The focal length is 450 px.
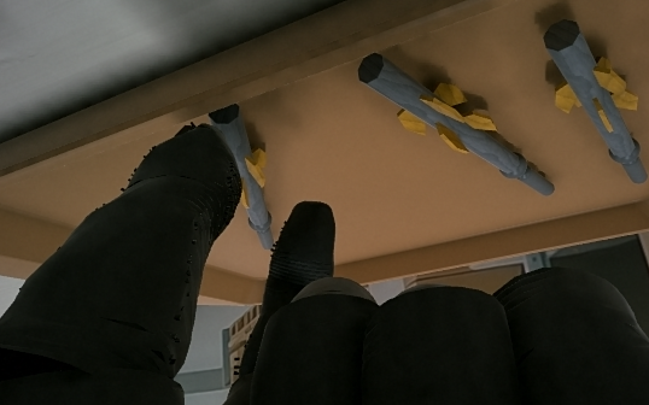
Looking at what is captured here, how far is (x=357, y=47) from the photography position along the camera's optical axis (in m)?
0.118

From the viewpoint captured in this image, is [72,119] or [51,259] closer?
[51,259]

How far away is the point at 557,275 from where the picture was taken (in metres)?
0.059

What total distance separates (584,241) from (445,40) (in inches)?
9.97

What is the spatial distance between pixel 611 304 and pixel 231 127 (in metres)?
0.125

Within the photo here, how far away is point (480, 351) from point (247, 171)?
152 millimetres

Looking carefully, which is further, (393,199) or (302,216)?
(393,199)

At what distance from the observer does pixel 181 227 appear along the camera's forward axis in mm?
66

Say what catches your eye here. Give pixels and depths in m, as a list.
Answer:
- dead stem (424, 99): 0.152 m

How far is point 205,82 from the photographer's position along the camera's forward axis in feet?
0.482

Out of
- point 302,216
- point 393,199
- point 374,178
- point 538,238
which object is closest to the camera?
point 302,216

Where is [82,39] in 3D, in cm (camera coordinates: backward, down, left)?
(-14.5, -5.2, 7.6)

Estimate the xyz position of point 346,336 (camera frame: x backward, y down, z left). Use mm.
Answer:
(-58, 17, -3)

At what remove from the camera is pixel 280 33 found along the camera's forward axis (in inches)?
5.62

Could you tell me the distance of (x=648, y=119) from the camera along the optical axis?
21.1 centimetres

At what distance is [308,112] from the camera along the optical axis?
184 millimetres

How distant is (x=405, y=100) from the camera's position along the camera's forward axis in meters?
0.151

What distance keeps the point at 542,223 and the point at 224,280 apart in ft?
0.880
